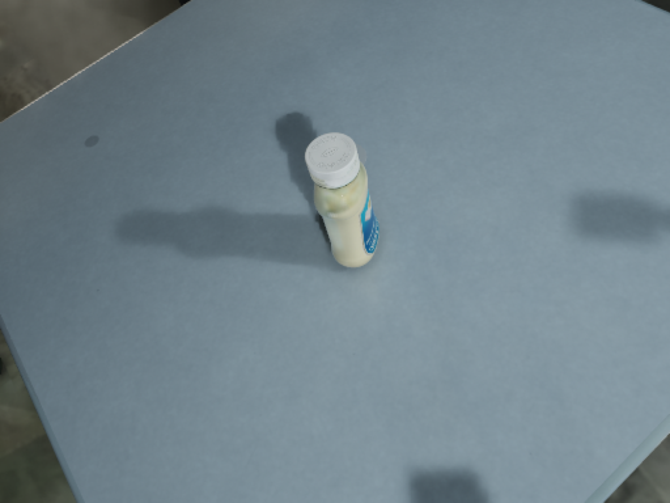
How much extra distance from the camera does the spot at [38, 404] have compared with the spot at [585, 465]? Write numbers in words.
One hundred nine millimetres
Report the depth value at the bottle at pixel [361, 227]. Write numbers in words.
Four hundred fifty-four millimetres
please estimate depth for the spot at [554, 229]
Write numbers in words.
Four hundred eighty-five millimetres
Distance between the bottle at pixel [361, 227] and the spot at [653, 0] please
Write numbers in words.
One thousand seven hundred six millimetres
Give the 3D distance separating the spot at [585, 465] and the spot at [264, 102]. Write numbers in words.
Five hundred two millimetres
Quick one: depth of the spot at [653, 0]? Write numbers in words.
One thousand six hundred thirty-five millimetres
